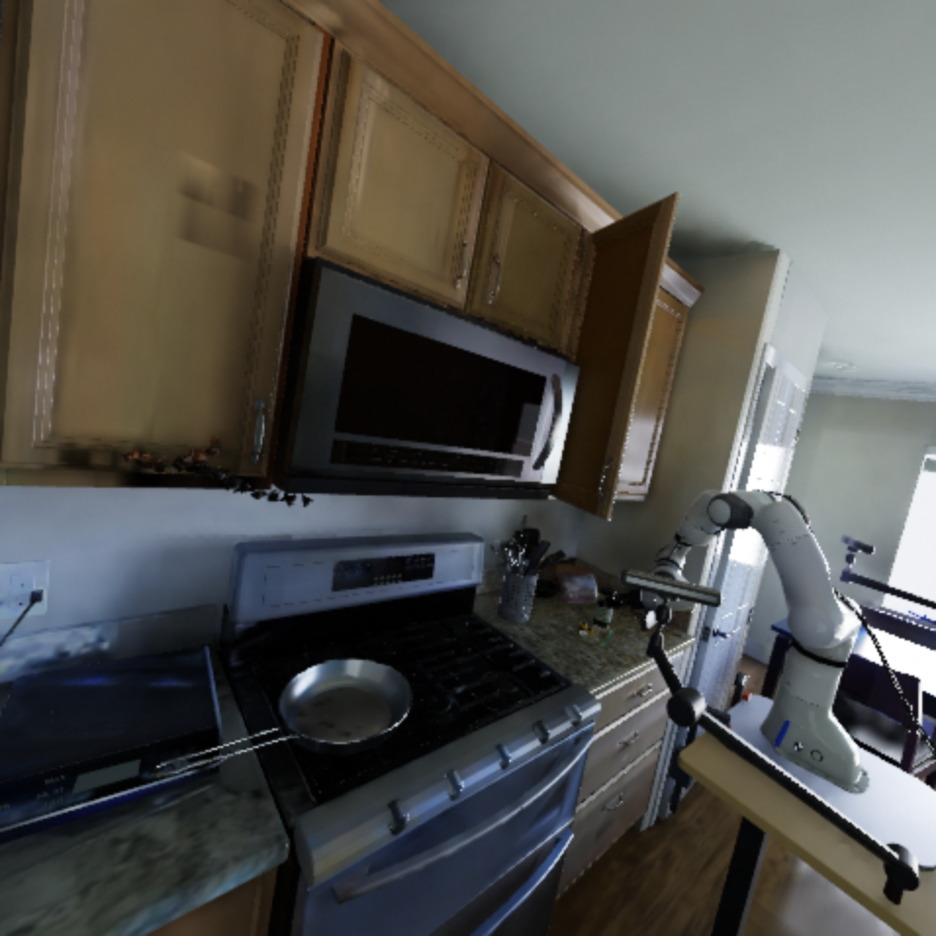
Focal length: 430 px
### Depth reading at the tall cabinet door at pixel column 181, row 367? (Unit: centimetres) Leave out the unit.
73.3

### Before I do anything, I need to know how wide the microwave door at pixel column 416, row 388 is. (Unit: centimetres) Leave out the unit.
37.9

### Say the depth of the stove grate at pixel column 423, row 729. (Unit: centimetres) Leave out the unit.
94.4

